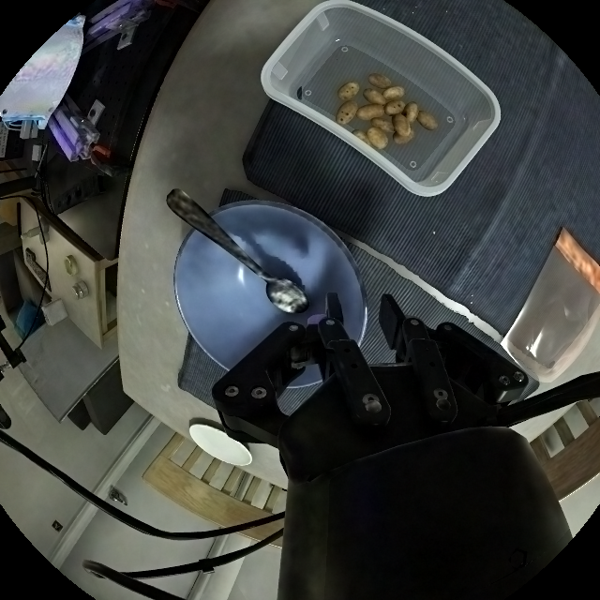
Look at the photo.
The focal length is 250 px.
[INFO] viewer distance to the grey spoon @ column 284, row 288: 22.0 centimeters
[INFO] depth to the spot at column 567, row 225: 13.8 centimeters
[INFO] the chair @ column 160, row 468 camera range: 47.3 centimeters
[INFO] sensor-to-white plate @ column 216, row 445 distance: 43.8 centimeters
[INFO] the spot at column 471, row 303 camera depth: 20.2 centimeters
